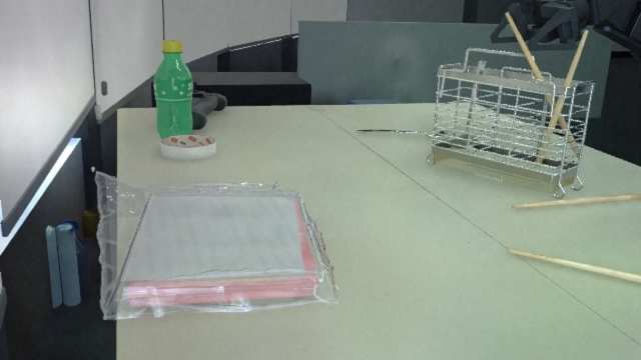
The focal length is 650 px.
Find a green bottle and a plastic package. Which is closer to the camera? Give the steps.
Green bottle: at (174, 101), depth ≈ 105.1 cm
Plastic package: at (148, 269), depth ≈ 55.3 cm
Depths: 55.3 < 105.1
Closer: plastic package
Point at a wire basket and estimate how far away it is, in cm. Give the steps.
Pixel: (471, 158)
Opposite edges: (434, 113), (585, 131)
Apparent size = √((585 - 434)² + (131 - 113)²) = 152 px
Real size ≈ 20.8 cm
Distance from the camera = focal length · real size / apparent size = 650 · 20.8 / 152 = 88.9 cm
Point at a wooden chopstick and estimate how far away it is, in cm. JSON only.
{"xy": [599, 199], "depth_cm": 85.4}
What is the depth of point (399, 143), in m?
1.13
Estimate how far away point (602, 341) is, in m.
0.52
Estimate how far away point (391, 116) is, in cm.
134.3
